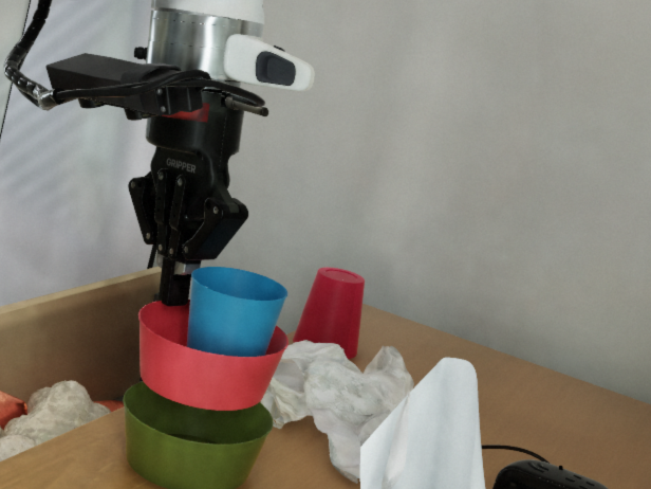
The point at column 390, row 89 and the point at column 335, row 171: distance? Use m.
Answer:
about 0.14 m
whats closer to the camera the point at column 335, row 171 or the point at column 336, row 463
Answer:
the point at column 336, row 463
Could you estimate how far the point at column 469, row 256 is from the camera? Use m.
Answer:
about 1.38 m
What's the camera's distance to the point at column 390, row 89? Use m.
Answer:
about 1.40 m
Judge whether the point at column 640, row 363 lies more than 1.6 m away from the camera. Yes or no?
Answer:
no
